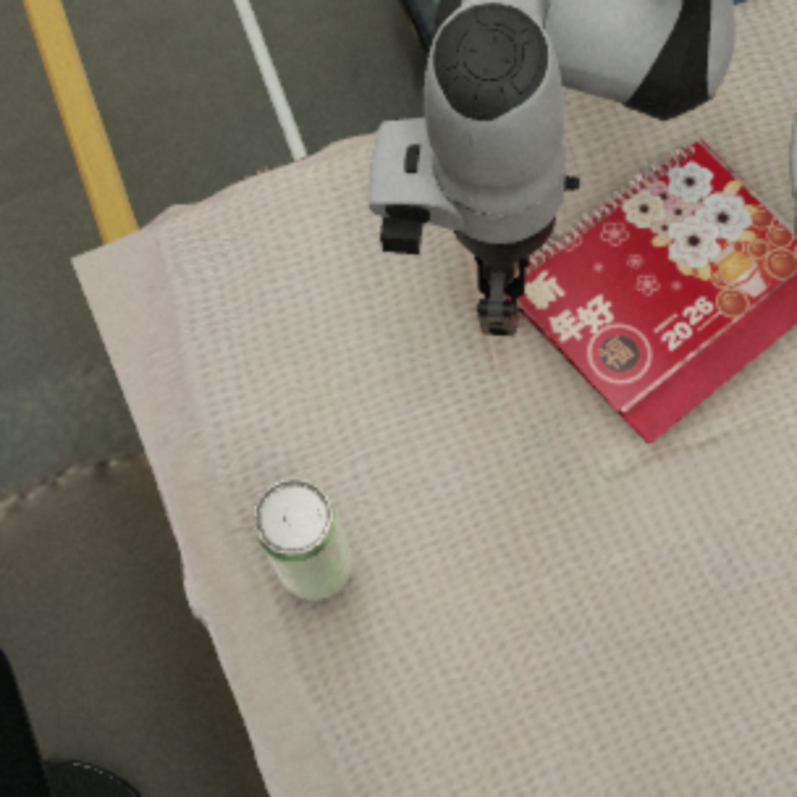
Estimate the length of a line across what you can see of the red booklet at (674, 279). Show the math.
Actual size ≈ 20.8 cm
Opposite edges: (572, 364), (766, 204)
Apparent size = √((766 − 572)² + (364 − 204)²) = 251 px
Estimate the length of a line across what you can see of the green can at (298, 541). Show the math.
Actual size ≈ 5.3 cm
Opposite edges: (267, 557), (339, 521)
Apparent size = √((339 − 267)² + (557 − 521)²) = 80 px
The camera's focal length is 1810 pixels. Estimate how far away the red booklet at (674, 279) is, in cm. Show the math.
Depth = focal length × actual size / apparent size = 1810 × 20.8 / 251 = 150.0 cm
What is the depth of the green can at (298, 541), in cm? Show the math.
Depth = focal length × actual size / apparent size = 1810 × 5.3 / 80 = 119.9 cm
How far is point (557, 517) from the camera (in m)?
1.374
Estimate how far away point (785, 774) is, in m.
1.309
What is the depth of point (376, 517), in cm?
137.1
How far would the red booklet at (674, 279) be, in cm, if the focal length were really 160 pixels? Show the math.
Depth = focal length × actual size / apparent size = 160 × 20.8 / 251 = 13.3 cm
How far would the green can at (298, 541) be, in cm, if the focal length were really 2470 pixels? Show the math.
Depth = focal length × actual size / apparent size = 2470 × 5.3 / 80 = 163.6 cm
